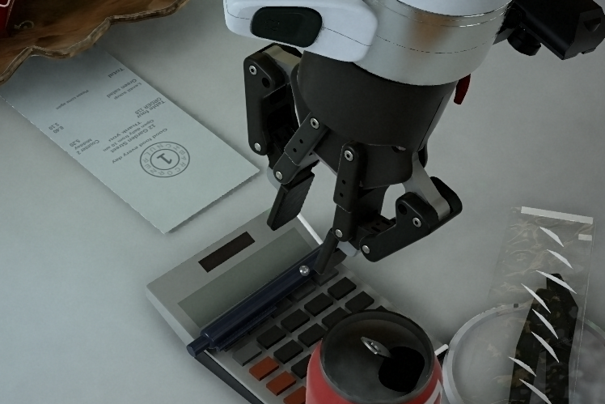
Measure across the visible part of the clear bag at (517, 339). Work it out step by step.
Real size ≈ 5.7 cm
Edges: (477, 335), (579, 347)
Size in the image = √((579 − 477)² + (347 − 335)²) = 103 px
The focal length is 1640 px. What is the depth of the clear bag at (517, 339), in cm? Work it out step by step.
Depth = focal length × real size / size in the image = 1640 × 5.7 / 103 = 90.8 cm
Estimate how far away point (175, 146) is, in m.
1.045
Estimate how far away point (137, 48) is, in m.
1.114
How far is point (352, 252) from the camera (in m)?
0.870
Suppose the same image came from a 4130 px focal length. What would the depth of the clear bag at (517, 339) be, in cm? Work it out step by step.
Depth = focal length × real size / size in the image = 4130 × 5.7 / 103 = 228.6 cm
